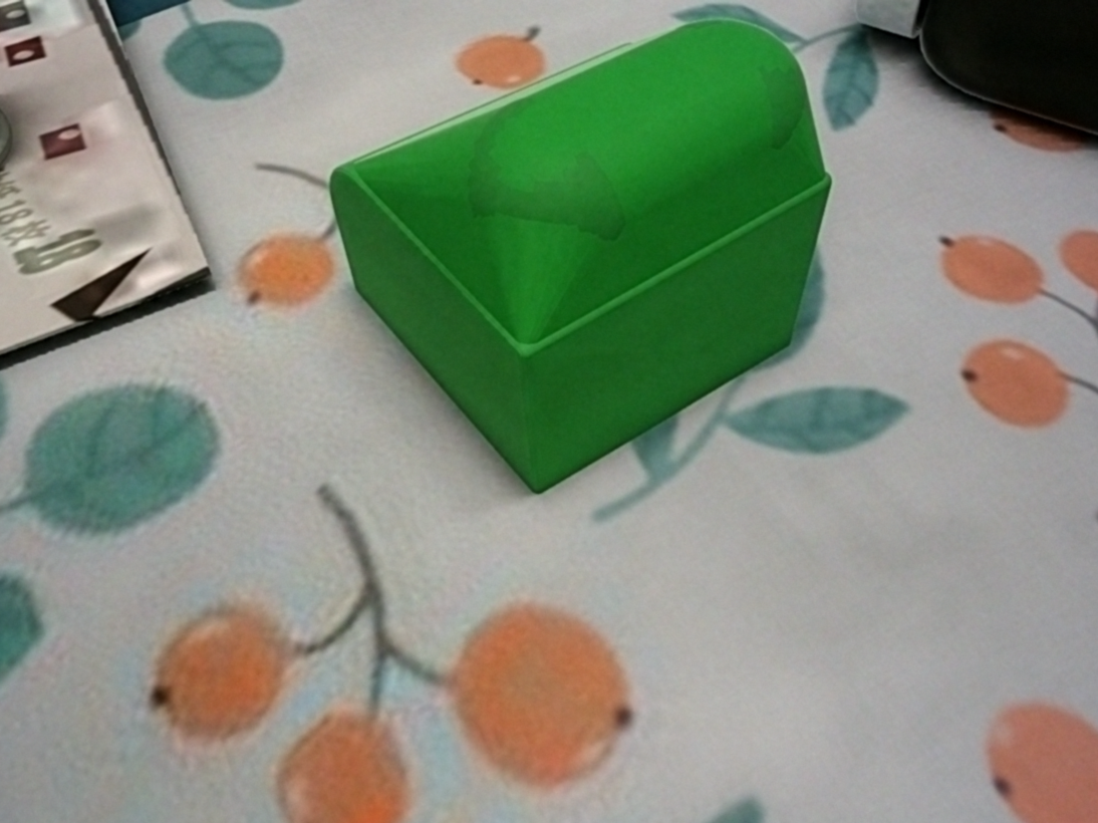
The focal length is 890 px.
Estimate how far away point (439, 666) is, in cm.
14.6
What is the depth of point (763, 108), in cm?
13.4
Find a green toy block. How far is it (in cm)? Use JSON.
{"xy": [667, 154], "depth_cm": 12.8}
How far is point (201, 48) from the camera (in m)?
0.241
